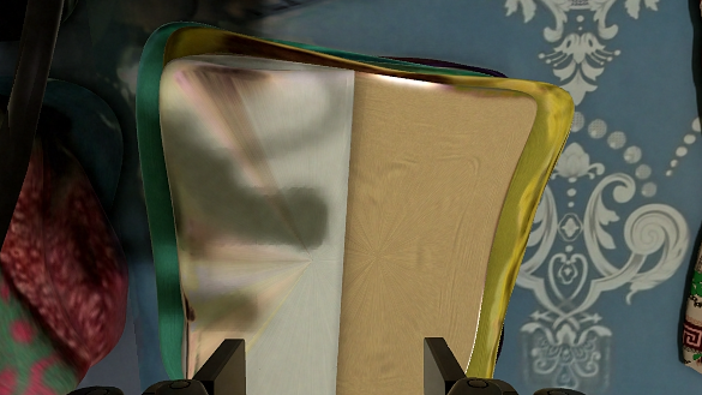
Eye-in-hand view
true distance the surface at (30, 225) to the surface at (30, 141): 389 mm
depth at the surface at (57, 189): 444 mm
the surface at (510, 391) ↔ the surface at (325, 198) distance: 206 mm
viewer distance to the surface at (30, 141): 99 mm
excess range of the surface at (462, 315) relative to the surface at (432, 90): 63 mm
estimated 3D distance, the surface at (462, 315) to the surface at (432, 90): 173 mm
the surface at (30, 225) z distance from camera: 421 mm
depth of the surface at (510, 391): 128 mm
